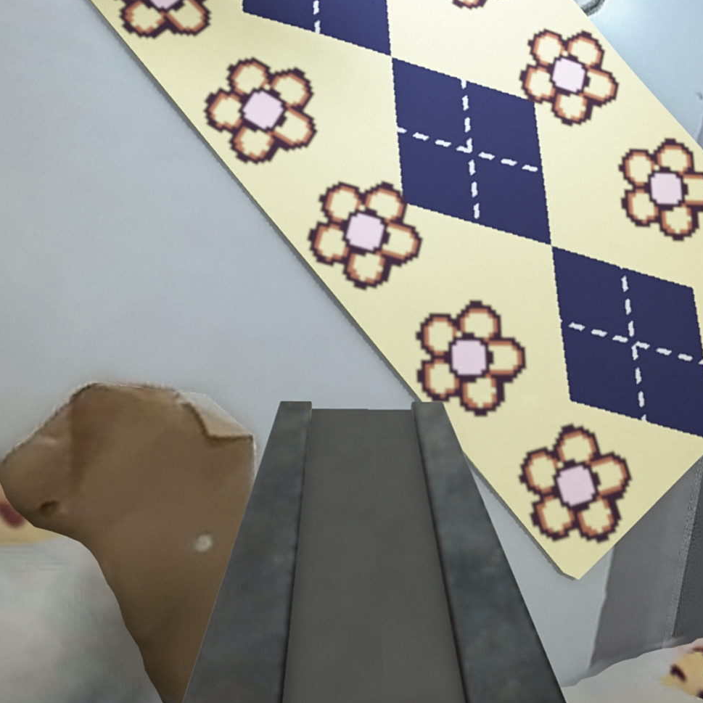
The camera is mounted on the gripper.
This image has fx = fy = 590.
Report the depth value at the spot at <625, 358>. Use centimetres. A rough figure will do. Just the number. 18
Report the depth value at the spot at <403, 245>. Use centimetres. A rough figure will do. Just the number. 18
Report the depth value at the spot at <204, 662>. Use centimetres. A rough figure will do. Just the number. 4
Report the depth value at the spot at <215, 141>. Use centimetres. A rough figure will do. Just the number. 18
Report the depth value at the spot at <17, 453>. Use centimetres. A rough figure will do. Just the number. 16
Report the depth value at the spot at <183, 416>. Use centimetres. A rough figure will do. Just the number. 17
